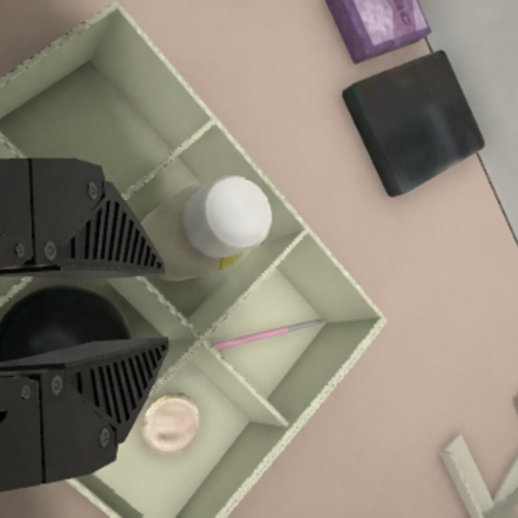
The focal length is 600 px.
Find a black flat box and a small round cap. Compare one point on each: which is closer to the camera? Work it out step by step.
Black flat box: pixel (413, 108), depth ≈ 45.8 cm
Small round cap: pixel (157, 430), depth ≈ 31.6 cm
Compare the depths: 31.6 < 45.8
Answer: small round cap
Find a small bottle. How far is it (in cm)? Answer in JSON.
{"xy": [217, 236], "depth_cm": 26.7}
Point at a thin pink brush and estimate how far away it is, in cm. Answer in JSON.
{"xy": [272, 334], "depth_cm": 37.1}
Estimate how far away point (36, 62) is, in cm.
26.8
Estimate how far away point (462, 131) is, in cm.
48.6
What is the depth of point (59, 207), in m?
0.143
